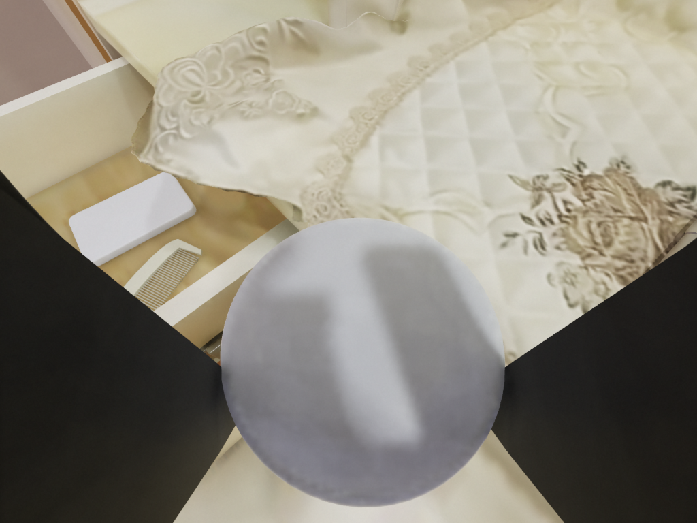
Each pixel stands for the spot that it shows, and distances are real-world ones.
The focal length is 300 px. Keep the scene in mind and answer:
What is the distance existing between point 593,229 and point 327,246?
0.159 metres

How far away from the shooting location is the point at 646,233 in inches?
6.48

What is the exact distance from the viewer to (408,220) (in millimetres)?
170

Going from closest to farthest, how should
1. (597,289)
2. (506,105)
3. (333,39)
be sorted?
(597,289)
(506,105)
(333,39)

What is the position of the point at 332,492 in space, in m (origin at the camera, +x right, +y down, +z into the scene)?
(-0.003, 0.049, 0.064)

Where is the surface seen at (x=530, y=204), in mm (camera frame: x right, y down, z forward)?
(105, -33, 174)

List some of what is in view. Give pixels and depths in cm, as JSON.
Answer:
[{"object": "round white compact", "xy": [374, 346], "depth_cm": 7.8}, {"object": "small white box", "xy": [122, 231], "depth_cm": 30.9}, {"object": "white comb", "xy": [137, 287], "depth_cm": 28.7}]

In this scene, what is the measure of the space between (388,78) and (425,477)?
252 millimetres

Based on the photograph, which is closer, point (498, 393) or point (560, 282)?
point (498, 393)

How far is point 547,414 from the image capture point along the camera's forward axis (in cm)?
6.2

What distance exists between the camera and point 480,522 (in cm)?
21.6

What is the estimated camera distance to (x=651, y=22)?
25.6 cm

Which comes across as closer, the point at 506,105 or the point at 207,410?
the point at 207,410

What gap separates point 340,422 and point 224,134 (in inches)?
7.72

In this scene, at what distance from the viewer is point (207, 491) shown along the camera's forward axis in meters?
0.226

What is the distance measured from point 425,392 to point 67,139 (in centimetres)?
45.4

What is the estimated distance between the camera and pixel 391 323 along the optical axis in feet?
0.266

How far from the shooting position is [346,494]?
64 millimetres
